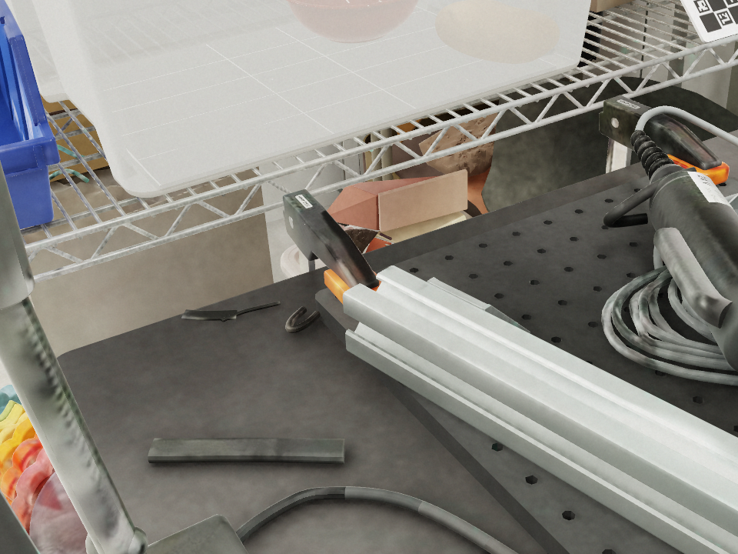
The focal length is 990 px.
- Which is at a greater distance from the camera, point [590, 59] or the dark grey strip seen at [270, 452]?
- point [590, 59]
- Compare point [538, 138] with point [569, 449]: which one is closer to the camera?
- point [569, 449]
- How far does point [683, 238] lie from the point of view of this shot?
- 52.3 centimetres
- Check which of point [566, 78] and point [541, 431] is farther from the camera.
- point [566, 78]
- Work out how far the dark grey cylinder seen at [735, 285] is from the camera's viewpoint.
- 47.5 centimetres
